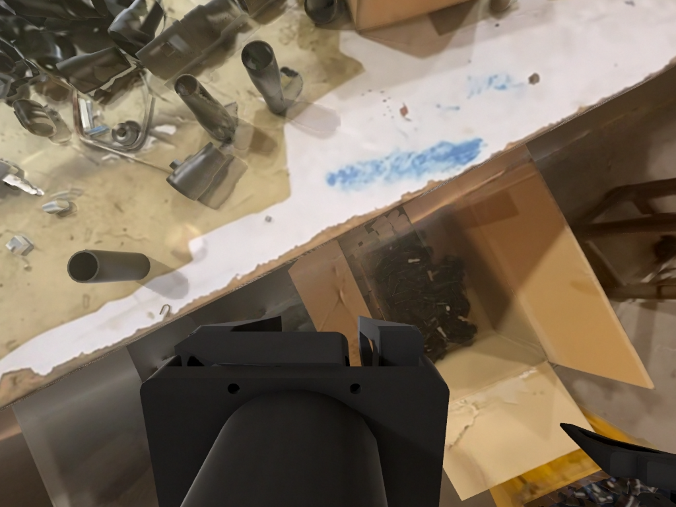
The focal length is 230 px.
what is distance of the fittings at (410, 261) to the camera
(Unit: metres)
Answer: 0.620 meters
How broad is the fitting at (107, 265) (metres)?
Answer: 0.023 meters
I'm wondering how far the fittings at (410, 261) is from the fitting at (107, 265). (Unit: metres)
Answer: 0.580 meters
Please report the distance between the lens and the fitting at (107, 265). (Unit: metres)
Answer: 0.162 meters
